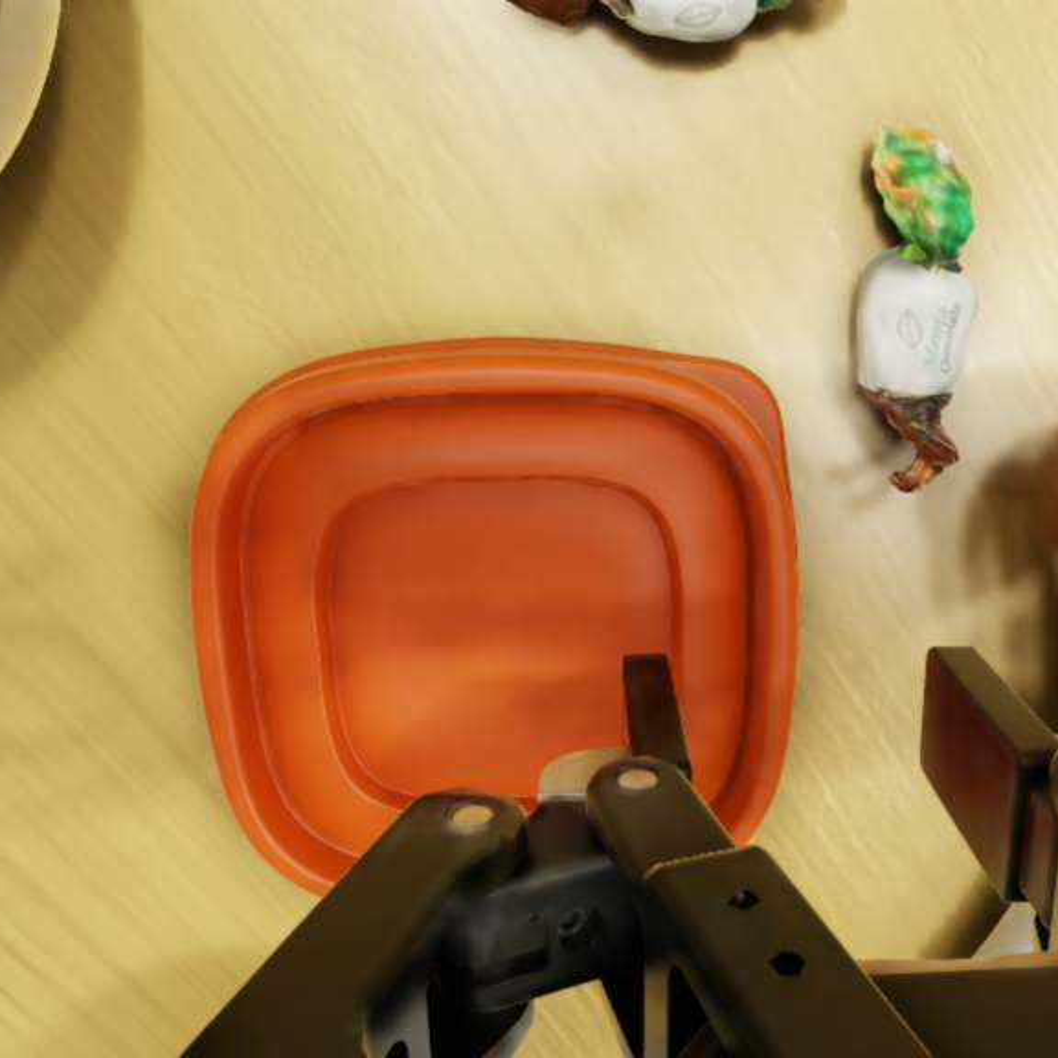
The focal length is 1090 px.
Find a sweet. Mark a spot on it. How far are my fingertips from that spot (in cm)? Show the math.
Where the fingertips would meet: at (793, 702), depth ≈ 17.3 cm
Sweet: at (934, 326), depth ≈ 18.7 cm
Ahead = object depth - fingertip depth = 18.7 - 17.3 = 1.4 cm
Right of the fingertips ≈ 2.6 cm
Down from the fingertips ≈ -6.3 cm
Straight-line distance = √(ahead² + right² + down²) = √(1.4² + 2.6² + (-6.3)²) = 7.0 cm
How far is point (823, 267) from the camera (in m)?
0.198
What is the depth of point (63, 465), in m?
0.198
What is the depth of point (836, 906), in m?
0.236
